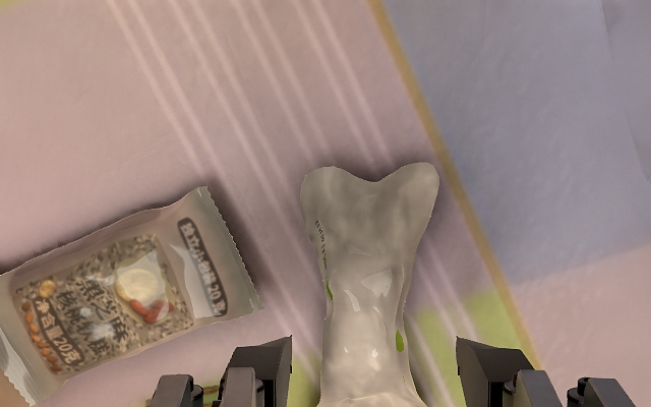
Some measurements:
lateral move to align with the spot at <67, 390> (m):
left 0.106
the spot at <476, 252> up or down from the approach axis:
up
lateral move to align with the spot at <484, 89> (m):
right 0.034
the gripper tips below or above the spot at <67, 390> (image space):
above
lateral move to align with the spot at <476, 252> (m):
right 0.034
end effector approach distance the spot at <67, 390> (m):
0.029
